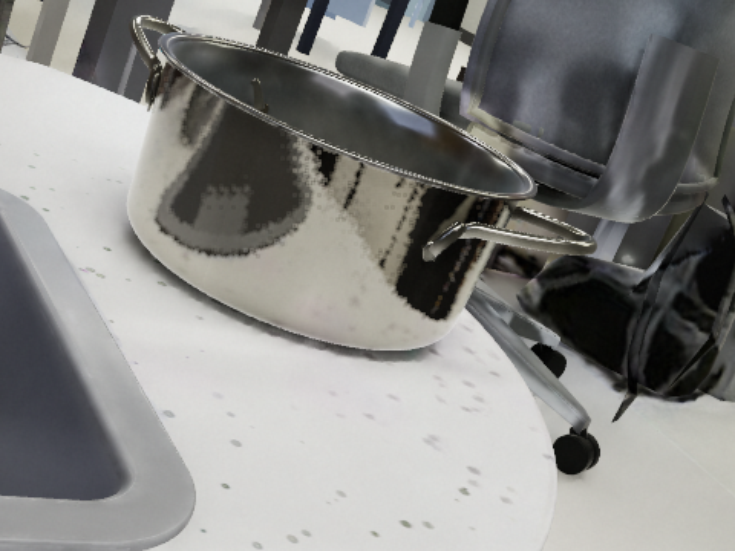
camera proximity point (69, 470) vs the silver pot at (296, 230): Point (69, 470).
range to point (109, 120): 19.6 in.
point (346, 305) depth (from camera): 13.5 in.
closest to lens, point (660, 17) or point (210, 409): Point (210, 409).
point (552, 95) z-depth: 63.3 in.
lens-to-point (426, 65) distance: 64.0 in.
